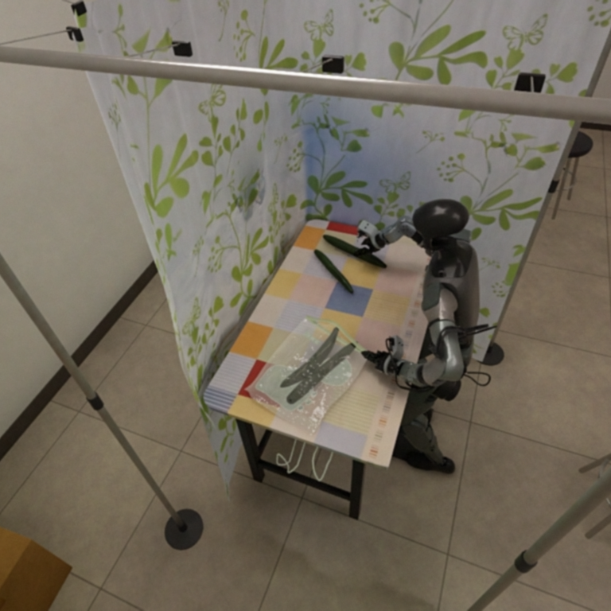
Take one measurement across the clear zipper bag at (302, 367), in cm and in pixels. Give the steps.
Actual size: about 27.0 cm
Endpoints: (277, 347), (340, 396)
Apparent size = sqrt((340 - 277)^2 + (396 - 347)^2) = 80 px
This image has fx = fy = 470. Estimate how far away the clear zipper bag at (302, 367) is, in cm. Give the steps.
Depth = focal length * actual size / apparent size = 470 * 27.0 / 80 = 158.6 cm
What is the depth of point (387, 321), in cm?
165.7
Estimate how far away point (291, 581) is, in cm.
179.5
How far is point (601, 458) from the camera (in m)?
1.851
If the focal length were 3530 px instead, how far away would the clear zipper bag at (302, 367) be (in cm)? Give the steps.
Depth = focal length * actual size / apparent size = 3530 * 27.0 / 80 = 1191.4 cm
